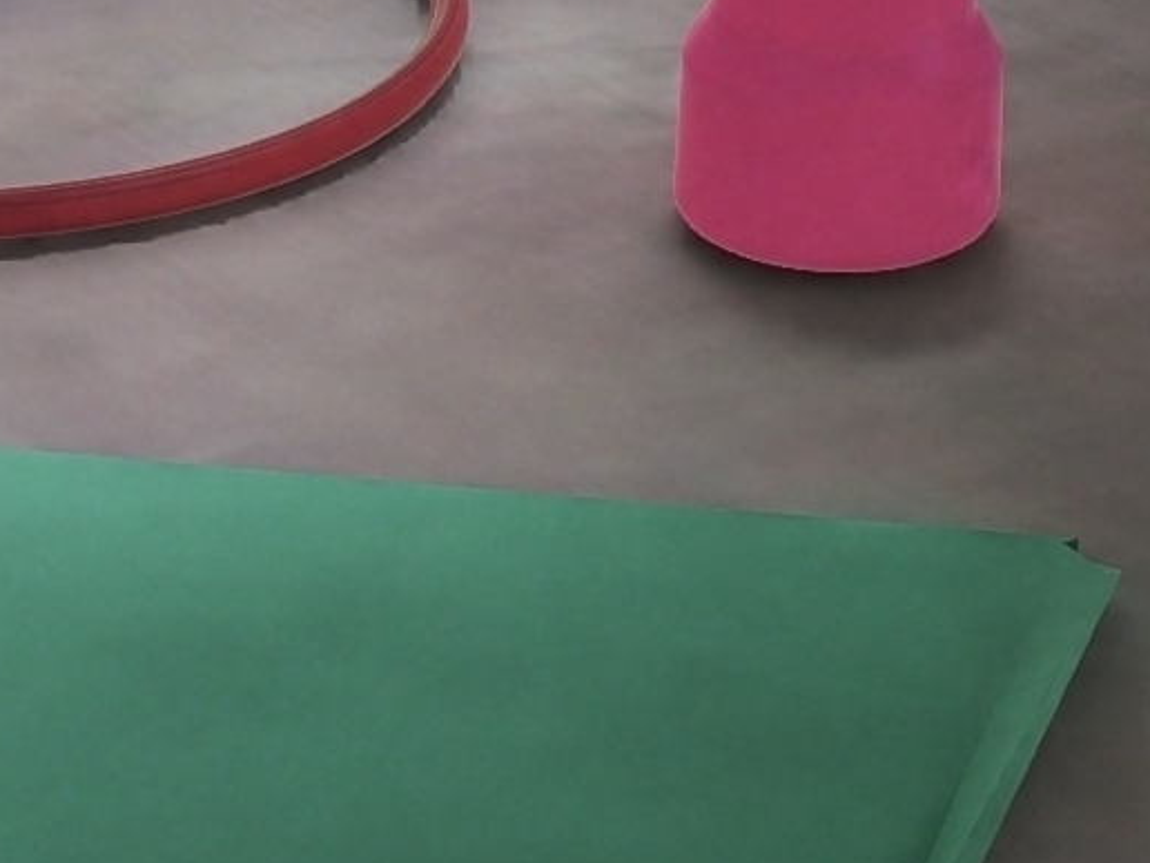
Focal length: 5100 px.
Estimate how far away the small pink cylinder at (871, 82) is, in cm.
50.5
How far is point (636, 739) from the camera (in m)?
0.425
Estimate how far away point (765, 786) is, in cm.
41.6
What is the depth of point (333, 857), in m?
0.410
